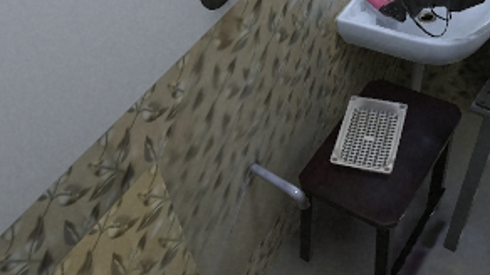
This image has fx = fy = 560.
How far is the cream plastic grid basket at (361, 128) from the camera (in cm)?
162.4
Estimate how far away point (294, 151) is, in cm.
178.2
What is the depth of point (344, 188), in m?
1.601
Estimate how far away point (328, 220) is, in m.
2.115
